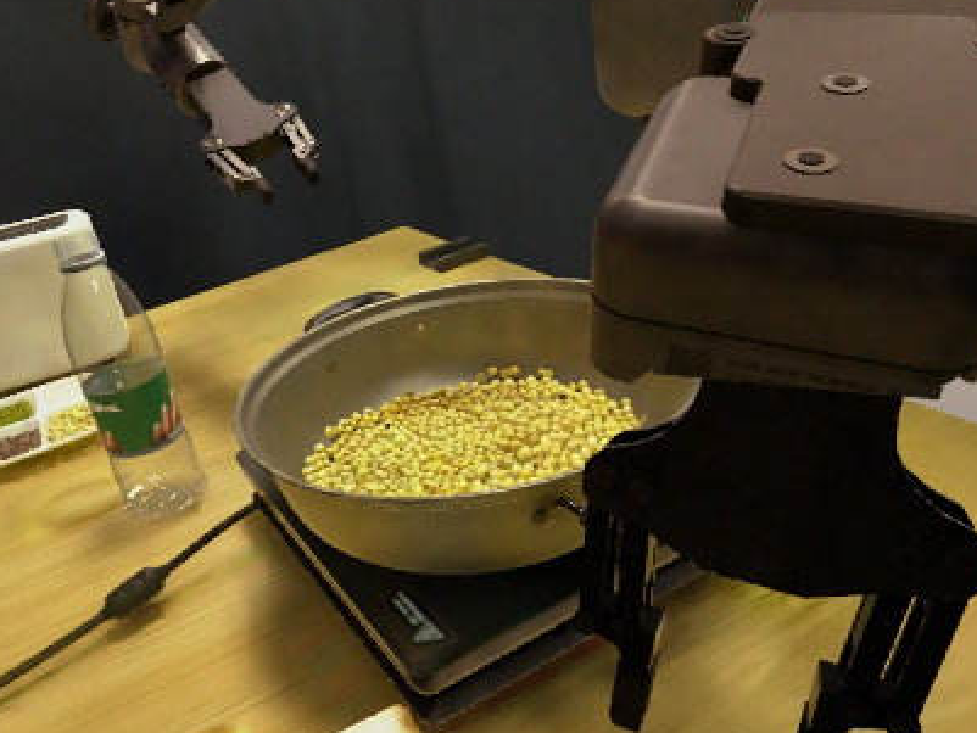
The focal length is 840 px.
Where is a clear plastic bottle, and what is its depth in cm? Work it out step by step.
Location: (130, 434)
Opposite edges: (72, 234), (172, 515)
Span in pixels = sqrt((172 - 72)^2 + (515 - 234)^2) = 298 px
Physical span ≈ 22.6 cm
Distance = focal length * physical span / span in pixels = 840 * 22.6 / 298 = 63.7 cm
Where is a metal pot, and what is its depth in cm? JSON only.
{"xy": [296, 417], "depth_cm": 57.2}
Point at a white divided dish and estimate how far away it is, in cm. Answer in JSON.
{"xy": [62, 393], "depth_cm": 92.3}
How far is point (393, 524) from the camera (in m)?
0.41
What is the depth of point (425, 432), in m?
0.58
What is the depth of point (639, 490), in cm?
21.5
